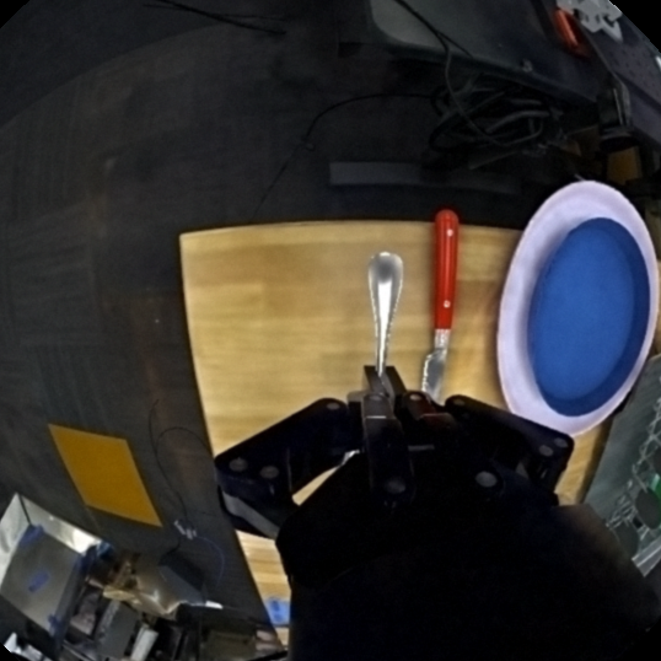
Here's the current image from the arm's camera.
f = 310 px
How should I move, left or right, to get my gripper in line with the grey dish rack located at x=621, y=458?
right

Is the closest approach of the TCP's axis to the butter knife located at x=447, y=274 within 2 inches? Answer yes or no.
no

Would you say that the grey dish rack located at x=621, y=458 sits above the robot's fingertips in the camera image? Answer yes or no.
no

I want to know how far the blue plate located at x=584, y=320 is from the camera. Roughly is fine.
roughly 8 inches

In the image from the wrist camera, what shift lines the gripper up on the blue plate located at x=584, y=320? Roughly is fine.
8 inches to the right, then 1 inch up

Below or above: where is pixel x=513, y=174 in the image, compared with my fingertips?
above

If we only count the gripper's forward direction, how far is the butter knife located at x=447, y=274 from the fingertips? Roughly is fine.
roughly 2 inches

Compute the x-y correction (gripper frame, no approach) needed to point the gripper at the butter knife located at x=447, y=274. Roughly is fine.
2 inches to the right, then 2 inches up

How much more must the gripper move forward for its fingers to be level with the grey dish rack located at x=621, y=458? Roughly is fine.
roughly 1 inch

